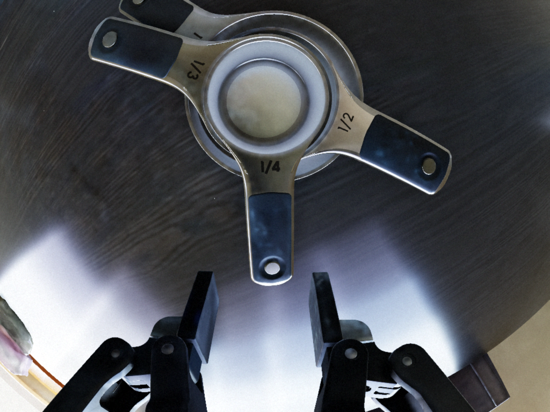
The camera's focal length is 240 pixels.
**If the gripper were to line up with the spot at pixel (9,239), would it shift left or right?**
Left

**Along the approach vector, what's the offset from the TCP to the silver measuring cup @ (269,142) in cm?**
5.3 centimeters

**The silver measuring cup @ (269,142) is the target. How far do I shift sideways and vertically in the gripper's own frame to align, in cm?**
0.3 centimeters right; 5.6 centimeters up

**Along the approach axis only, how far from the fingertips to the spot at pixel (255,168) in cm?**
2.7 centimeters

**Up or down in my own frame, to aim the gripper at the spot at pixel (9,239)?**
Down

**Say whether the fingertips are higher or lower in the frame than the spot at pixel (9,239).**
Lower

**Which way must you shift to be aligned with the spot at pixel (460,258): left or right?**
Right

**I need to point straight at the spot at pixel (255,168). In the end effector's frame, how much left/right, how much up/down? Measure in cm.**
0.4 centimeters left; 4.8 centimeters up

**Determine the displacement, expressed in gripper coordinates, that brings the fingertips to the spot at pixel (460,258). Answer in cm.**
19.7 centimeters right; 5.1 centimeters down; 6.8 centimeters forward

